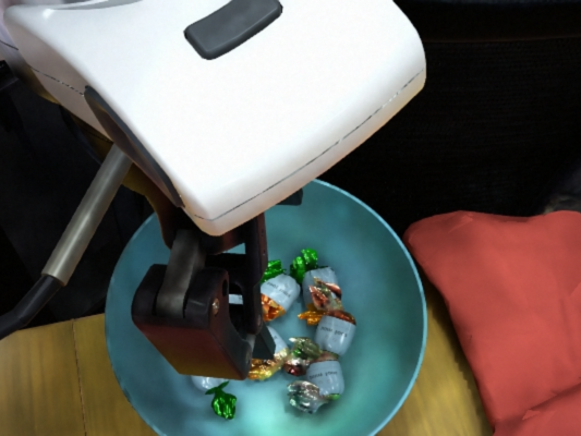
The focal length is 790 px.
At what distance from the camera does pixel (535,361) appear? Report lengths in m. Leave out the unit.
0.467
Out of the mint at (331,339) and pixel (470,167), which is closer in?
mint at (331,339)
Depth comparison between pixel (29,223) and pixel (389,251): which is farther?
pixel (29,223)
